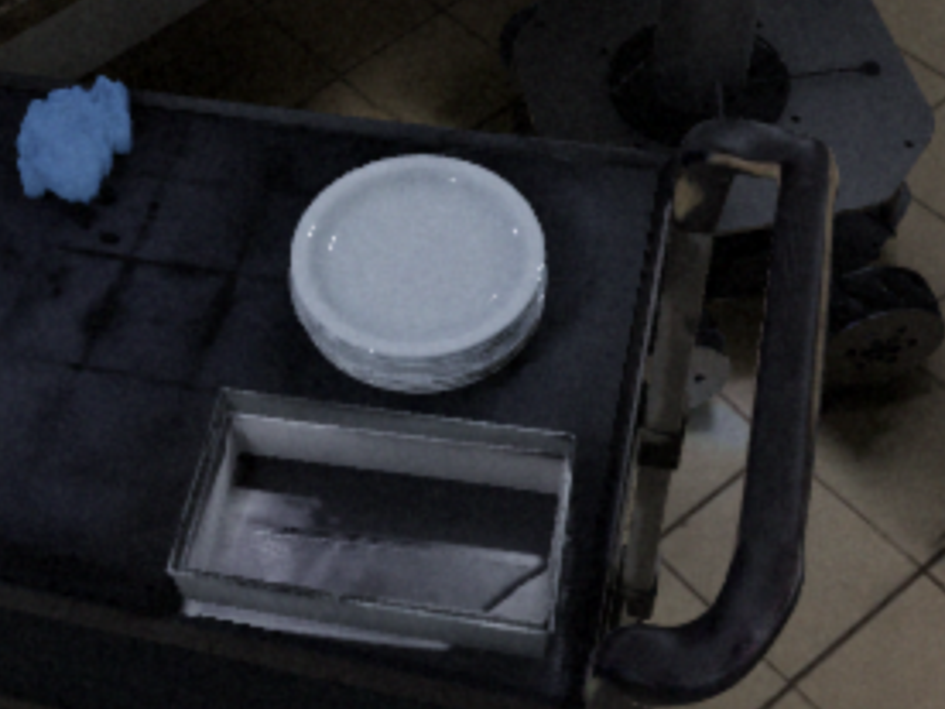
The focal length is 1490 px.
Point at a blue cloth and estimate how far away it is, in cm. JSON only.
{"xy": [87, 131], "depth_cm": 137.2}
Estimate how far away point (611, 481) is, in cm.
112.6
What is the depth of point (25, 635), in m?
1.499
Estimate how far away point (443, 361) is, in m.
1.150
